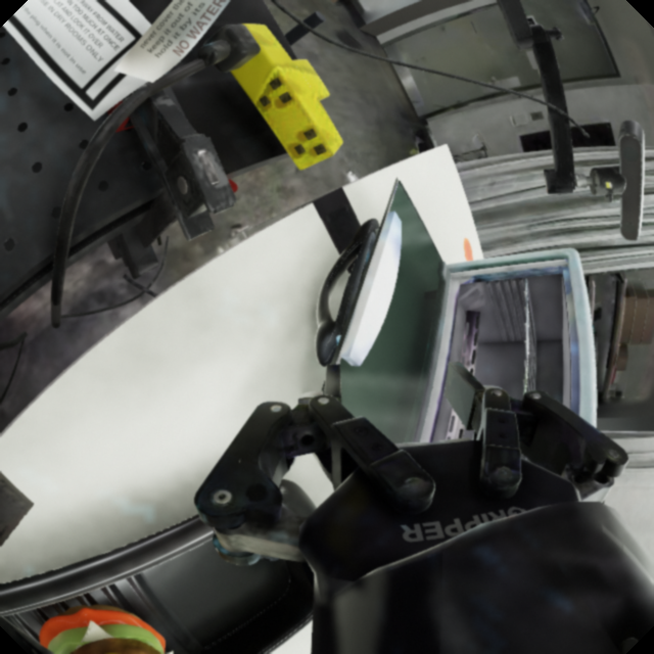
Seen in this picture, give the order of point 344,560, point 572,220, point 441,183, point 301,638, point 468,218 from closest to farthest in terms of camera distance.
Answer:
point 344,560 → point 301,638 → point 441,183 → point 468,218 → point 572,220

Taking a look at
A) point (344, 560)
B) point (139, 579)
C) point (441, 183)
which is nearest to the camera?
point (344, 560)

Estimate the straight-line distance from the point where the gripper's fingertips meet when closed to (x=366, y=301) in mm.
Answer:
51

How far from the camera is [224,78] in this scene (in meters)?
0.164

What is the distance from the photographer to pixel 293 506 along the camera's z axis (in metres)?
0.160

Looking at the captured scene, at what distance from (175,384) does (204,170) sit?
0.108 m

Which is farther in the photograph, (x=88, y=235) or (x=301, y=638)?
(x=301, y=638)

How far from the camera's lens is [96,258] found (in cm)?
67.6

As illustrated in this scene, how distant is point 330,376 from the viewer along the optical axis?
145mm

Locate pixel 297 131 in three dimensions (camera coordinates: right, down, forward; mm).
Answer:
(-18, -123, 164)

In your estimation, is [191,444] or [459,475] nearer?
[459,475]

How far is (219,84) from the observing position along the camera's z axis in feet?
0.530

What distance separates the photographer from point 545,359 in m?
0.364

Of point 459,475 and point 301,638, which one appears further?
point 301,638

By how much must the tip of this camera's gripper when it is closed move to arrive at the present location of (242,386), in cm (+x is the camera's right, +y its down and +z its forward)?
(-8.8, 0.9, 1.1)

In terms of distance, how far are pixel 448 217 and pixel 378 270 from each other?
0.387 m

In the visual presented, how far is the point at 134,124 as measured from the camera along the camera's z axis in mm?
100

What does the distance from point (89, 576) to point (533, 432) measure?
0.206 m

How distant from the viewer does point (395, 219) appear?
0.229 m

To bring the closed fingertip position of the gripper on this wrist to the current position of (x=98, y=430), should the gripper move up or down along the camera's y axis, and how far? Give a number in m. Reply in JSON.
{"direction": "down", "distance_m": 0.022}

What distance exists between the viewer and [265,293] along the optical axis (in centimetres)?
19.6

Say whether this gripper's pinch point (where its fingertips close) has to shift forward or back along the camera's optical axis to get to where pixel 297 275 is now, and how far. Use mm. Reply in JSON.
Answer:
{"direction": "forward", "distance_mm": 51}

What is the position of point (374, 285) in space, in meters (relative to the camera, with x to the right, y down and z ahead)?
(0.031, -0.027, 0.198)

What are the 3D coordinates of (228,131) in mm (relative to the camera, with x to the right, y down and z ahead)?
(-67, -133, 171)

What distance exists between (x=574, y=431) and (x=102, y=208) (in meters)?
0.215

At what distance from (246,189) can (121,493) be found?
116.7cm
